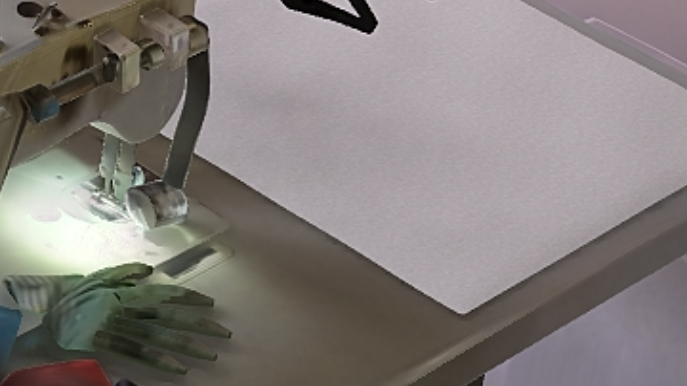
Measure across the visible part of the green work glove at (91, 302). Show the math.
Physical span ~ 18.6 cm
Edge pixels: (2, 282), (230, 335)
Span in the image = sqrt((230 - 2)**2 + (335 - 282)**2) = 234 px
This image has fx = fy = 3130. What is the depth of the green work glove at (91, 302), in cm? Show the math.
Depth = focal length * physical span / span in the image = 3130 * 18.6 / 234 = 248.8 cm
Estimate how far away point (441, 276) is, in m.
2.540
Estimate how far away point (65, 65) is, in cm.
239.3
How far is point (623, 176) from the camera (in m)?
2.687
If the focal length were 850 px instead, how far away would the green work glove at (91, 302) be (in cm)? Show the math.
Depth = focal length * physical span / span in the image = 850 * 18.6 / 234 = 67.6 cm
